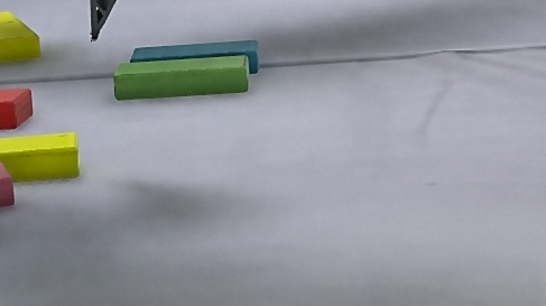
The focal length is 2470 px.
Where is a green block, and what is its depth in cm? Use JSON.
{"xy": [233, 80], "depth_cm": 111.9}
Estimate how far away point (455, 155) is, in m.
0.96
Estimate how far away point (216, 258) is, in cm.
83.5
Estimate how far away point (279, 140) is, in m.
1.01
